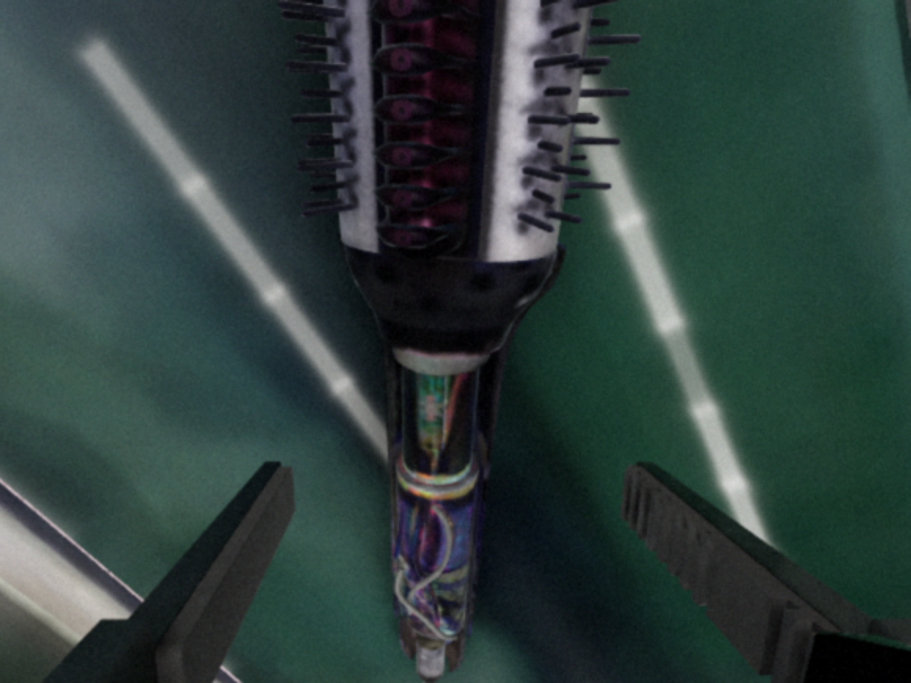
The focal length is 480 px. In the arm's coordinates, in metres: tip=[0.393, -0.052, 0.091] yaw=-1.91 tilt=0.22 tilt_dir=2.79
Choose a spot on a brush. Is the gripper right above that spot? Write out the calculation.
Brush: pixel (429, 90)
Where the gripper would land: (442, 383)
Gap right in the image: about -0.006 m
Gap up in the image: about 0.081 m
Image right, in the arm's axes = (cos(yaw), sin(yaw)) = (cos(-1.91), sin(-1.91)) = (-0.333, -0.943)
Image up, in the arm's axes = (-sin(yaw), cos(yaw)) = (0.943, -0.333)
Move = gap right * image right + gap up * image up = -0.006 * (-0.333, -0.943) + 0.081 * (0.943, -0.333) = (0.078, -0.021) m
Goal = tip + move = (0.393, -0.052) + (0.078, -0.021) = (0.471, -0.073) m
Length of the move = sqrt(0.078^2 + (-0.021)^2) = 0.081 m
Lined up (within 0.02 m)? 0.081 >= 0.02, so no
